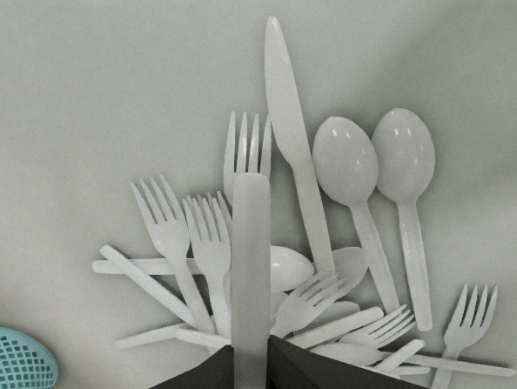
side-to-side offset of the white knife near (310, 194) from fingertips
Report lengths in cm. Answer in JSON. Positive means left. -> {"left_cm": -3.7}
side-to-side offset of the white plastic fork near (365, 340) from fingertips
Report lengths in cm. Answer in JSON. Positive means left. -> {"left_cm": -8.6}
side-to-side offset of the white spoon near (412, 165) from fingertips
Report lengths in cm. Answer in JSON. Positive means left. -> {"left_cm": -8.8}
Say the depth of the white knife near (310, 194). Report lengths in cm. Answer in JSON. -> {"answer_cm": 19.0}
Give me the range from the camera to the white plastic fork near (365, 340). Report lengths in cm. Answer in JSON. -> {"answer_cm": 23.5}
